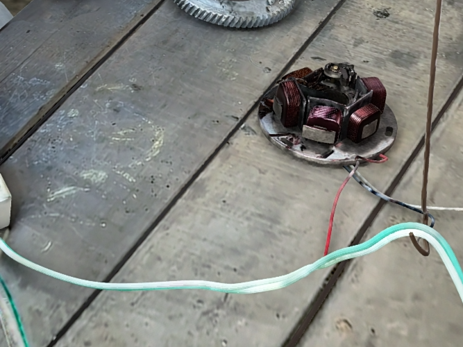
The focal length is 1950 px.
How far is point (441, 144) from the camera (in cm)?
165.9
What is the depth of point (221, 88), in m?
1.679
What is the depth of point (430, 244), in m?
1.548
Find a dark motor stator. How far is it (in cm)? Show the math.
Position in the image: (351, 123)
Opposite edges: (261, 129), (387, 105)
Apparent size = √((387 - 261)² + (129 - 105)²) = 128 px
Real size ≈ 11.0 cm
Distance = focal length × real size / apparent size = 1950 × 11.0 / 128 = 167.6 cm
